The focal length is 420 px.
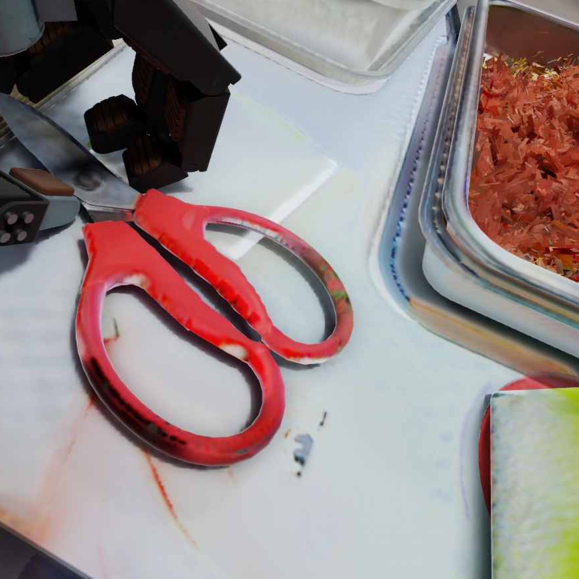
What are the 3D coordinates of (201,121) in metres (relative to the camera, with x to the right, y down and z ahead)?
(-0.035, -0.068, 0.160)

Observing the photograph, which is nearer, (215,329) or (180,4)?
(180,4)

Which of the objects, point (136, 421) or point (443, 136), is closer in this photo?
point (136, 421)

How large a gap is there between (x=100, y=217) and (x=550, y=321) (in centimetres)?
19.8

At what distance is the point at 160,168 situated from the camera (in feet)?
0.587

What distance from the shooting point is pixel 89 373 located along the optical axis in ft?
0.444

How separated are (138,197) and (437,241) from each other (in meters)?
0.129

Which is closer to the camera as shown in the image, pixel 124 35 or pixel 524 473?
pixel 124 35

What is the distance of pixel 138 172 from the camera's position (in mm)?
179

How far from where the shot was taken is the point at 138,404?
134 mm

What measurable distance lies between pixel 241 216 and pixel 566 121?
0.807 ft

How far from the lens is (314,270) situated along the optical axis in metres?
0.186

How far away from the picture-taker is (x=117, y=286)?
161 mm

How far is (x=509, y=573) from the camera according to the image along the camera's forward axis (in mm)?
139

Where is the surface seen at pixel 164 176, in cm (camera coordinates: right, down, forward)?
(-5.8, -5.3, 18.6)

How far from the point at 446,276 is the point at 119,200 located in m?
0.150

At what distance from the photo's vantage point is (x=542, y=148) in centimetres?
25.9
